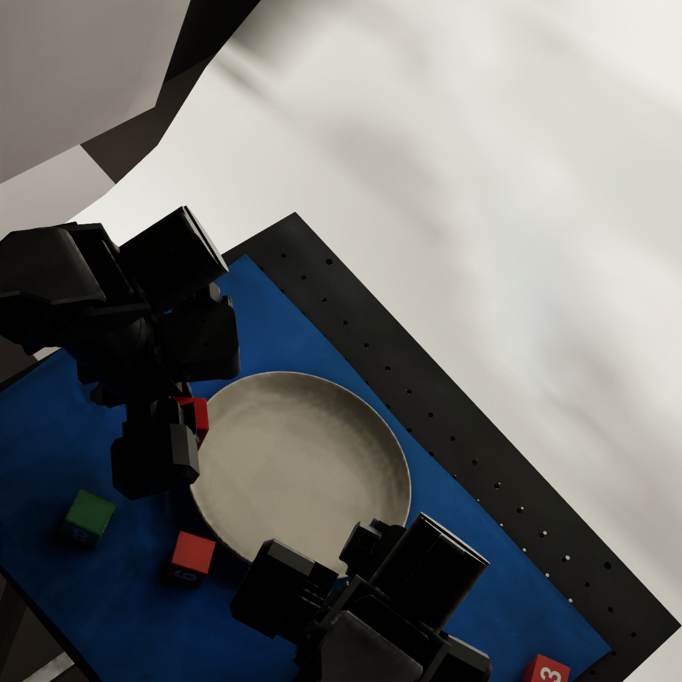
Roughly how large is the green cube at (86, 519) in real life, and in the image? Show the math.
Real size ≈ 4.0 cm
Opposite edges: (77, 540), (98, 496)
Size in the image = √((98 − 77)² + (540 − 496)²) = 49 px
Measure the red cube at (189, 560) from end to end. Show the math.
Real size ≈ 3.9 cm
Opposite edges: (183, 582), (197, 536)
Size in the image = √((197 − 183)² + (582 − 536)²) = 48 px
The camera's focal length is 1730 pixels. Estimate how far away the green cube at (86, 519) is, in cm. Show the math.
Distance = focal length × real size ÷ size in the image = 1730 × 4.0 ÷ 49 = 141.2 cm
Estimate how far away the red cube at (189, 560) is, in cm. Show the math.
Distance = focal length × real size ÷ size in the image = 1730 × 3.9 ÷ 48 = 140.6 cm
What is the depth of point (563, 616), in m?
1.490
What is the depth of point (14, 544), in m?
1.372
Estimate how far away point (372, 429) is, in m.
1.516
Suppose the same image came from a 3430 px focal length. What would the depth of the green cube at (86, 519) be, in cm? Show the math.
Distance = focal length × real size ÷ size in the image = 3430 × 4.0 ÷ 49 = 280.0 cm
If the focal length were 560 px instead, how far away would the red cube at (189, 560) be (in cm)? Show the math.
Distance = focal length × real size ÷ size in the image = 560 × 3.9 ÷ 48 = 45.5 cm
